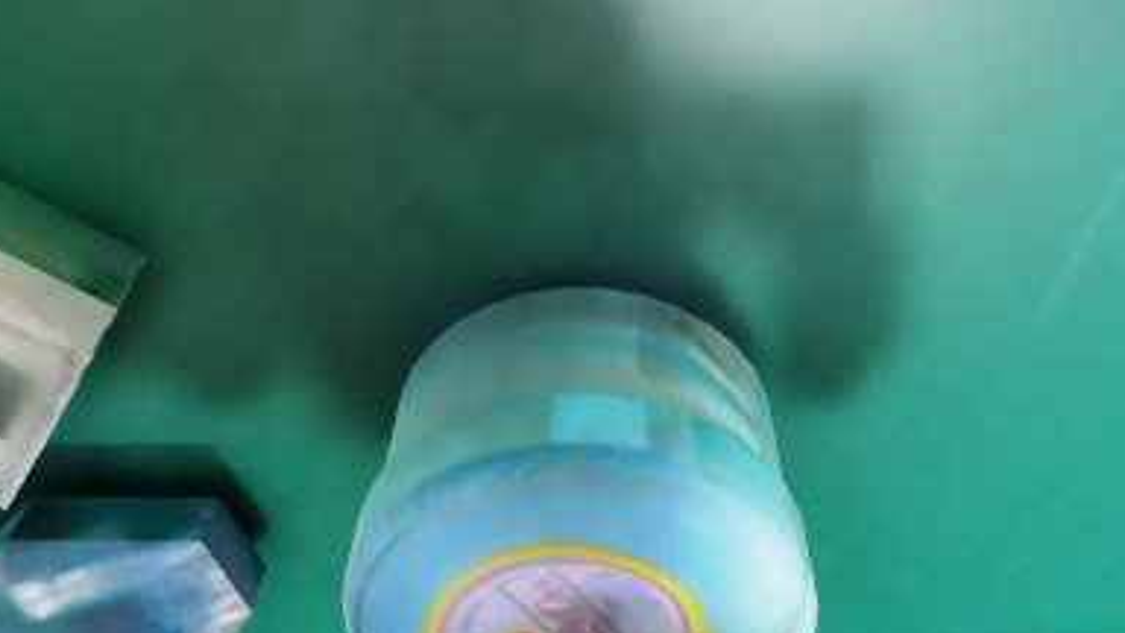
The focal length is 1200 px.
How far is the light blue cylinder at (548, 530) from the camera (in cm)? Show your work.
True size ≈ 4.8 cm
Opposite edges: (357, 530), (802, 530)
Size in pixels = 802 − 357 = 445 px
Depth = focal length × true size / size in pixels = 1200 × 4.8 / 445 = 12.9 cm
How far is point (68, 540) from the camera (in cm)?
15.7
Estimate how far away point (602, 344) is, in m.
0.14
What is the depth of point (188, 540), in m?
0.16
